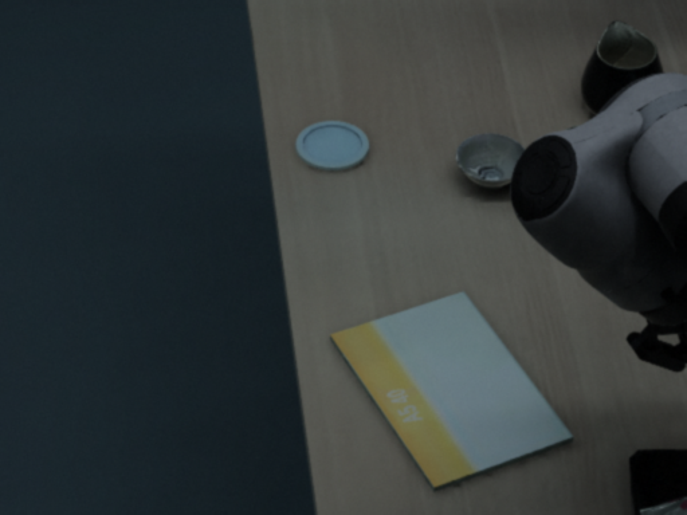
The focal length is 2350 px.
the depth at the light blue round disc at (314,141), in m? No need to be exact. 2.5
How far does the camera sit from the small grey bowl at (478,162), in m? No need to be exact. 2.4
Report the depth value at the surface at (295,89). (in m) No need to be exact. 2.5
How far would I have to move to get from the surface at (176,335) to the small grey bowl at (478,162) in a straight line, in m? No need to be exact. 1.1
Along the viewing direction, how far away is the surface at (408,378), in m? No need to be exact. 2.2
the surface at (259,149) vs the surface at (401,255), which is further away surface at (259,149)
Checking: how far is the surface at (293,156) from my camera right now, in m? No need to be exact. 2.4
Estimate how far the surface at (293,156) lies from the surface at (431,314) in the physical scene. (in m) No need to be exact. 0.3
